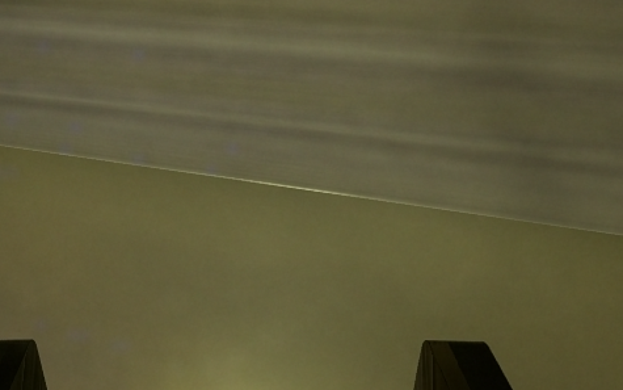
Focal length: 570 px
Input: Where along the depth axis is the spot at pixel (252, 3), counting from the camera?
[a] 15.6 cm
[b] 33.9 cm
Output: [a]
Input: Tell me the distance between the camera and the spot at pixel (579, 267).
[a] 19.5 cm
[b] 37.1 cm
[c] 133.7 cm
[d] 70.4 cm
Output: [a]
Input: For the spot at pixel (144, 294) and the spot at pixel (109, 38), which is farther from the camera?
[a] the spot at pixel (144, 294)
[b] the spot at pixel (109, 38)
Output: [a]
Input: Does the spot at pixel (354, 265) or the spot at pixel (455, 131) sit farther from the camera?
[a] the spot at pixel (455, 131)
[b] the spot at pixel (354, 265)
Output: [b]
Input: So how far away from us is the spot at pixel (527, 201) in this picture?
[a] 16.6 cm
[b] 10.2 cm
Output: [a]
